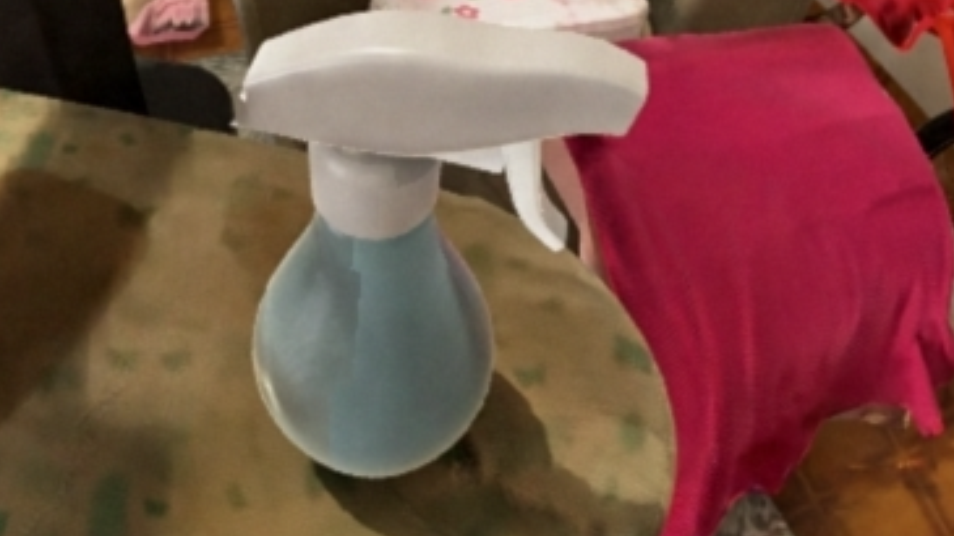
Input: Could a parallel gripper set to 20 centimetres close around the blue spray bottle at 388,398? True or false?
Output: True
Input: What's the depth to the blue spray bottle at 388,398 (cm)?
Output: 21.9
